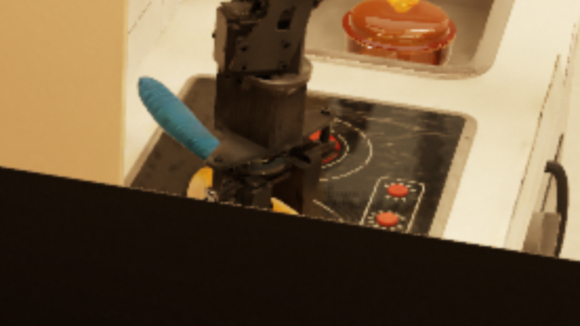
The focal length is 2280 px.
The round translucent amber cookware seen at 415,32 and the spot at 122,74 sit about 0.51 m from each other.
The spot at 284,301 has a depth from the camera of 0.86 m.
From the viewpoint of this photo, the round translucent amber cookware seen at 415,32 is 1.66 m away.
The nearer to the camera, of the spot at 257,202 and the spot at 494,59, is the spot at 257,202.
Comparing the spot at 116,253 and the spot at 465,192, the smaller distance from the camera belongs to the spot at 116,253.
